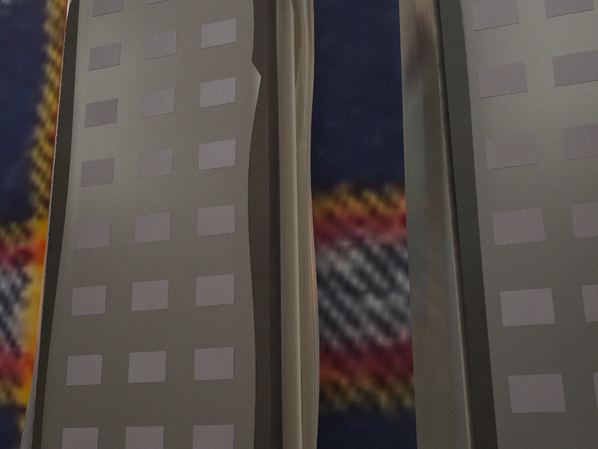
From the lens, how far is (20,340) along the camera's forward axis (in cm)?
15.3

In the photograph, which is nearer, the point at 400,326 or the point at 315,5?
the point at 400,326

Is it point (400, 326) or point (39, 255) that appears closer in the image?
point (400, 326)

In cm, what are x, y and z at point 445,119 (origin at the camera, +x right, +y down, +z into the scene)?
(2.3, -1.7, 11.0)

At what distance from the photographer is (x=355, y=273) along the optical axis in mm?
132

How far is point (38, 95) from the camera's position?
0.558 ft

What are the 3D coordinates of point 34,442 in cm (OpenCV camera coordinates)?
(-4.6, 3.7, 11.9)

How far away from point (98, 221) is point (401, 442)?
0.221 feet

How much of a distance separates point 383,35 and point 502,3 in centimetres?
3.7

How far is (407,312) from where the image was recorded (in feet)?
0.42

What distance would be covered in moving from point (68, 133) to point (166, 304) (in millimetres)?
42

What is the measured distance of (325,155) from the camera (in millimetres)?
141

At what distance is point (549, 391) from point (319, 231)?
0.186ft

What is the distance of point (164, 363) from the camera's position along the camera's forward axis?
0.378 feet

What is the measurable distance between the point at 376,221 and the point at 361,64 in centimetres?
3.4

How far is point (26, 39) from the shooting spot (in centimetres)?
17.6

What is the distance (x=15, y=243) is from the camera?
0.16m

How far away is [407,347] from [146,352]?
0.05 m

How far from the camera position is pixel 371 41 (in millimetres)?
145

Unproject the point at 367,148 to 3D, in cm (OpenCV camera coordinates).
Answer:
(1.4, -1.5, 13.9)
